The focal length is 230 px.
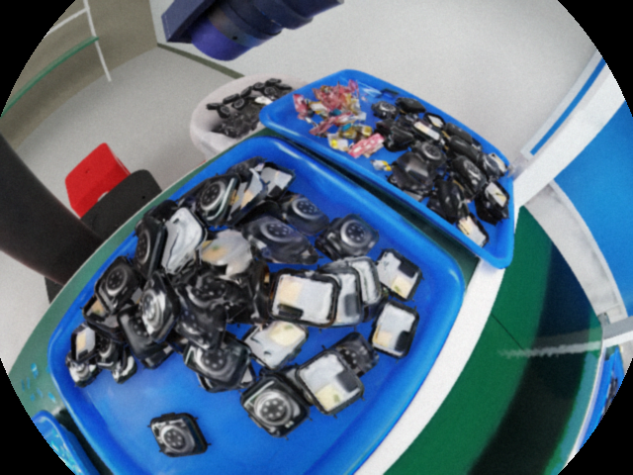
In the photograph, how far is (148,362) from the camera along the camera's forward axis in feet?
0.412

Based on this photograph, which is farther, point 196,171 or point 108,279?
point 196,171

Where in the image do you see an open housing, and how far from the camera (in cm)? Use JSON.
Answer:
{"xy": [301, 293], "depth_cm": 14.7}

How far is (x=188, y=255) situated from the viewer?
141 millimetres

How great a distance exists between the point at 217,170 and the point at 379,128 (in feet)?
0.620

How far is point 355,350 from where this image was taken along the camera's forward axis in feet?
0.493

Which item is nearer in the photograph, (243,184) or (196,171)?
(243,184)

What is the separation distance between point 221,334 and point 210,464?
11.8 centimetres

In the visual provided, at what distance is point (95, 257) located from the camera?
0.552 ft

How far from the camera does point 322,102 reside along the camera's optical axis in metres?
0.261

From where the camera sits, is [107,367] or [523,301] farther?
[523,301]

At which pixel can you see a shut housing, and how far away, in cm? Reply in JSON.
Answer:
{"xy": [214, 198], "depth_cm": 15.4}

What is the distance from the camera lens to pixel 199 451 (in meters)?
0.101

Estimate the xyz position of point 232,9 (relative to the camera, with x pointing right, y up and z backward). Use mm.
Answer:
(-58, 157, -98)

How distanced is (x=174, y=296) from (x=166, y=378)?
8.0cm

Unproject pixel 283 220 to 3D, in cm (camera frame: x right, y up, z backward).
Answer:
(-2.6, 1.4, -18.3)

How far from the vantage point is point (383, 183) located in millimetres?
203

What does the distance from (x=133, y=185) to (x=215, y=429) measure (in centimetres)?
77.8

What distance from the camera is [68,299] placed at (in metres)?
0.142
